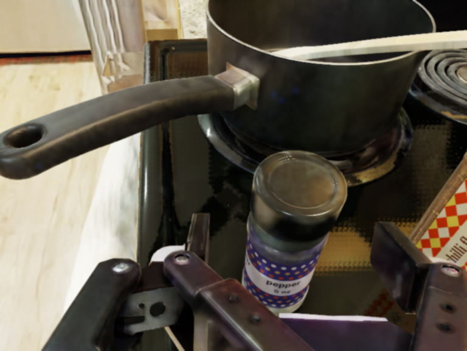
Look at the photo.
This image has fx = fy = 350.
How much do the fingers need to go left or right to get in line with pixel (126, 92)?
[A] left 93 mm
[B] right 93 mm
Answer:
A
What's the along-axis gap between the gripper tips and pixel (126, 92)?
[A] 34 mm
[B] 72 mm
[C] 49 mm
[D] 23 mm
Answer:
B
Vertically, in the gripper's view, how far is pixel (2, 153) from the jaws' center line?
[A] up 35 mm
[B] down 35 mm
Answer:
A
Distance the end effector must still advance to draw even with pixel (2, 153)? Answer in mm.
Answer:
13 mm
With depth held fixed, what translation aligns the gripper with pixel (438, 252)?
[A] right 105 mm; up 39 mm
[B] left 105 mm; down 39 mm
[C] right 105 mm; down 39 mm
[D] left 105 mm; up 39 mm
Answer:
C
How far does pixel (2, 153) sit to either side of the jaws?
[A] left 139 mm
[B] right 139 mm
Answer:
A
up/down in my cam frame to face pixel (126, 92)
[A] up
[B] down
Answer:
A
